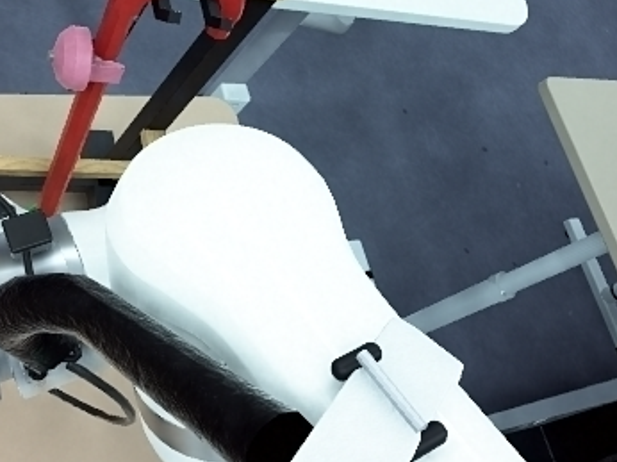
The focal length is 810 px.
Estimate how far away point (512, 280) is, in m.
1.70
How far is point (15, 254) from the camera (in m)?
0.39
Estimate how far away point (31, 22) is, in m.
1.98
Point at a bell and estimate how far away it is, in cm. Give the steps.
Position in the image: (82, 66)
Opposite edges: (57, 38), (98, 81)
Size in the image = √((98 − 57)² + (81 − 38)²) = 59 px
Actual size ≈ 3.7 cm
Distance from the camera = focal length × actual size ÷ size in the image = 810 × 3.7 ÷ 59 = 50.8 cm
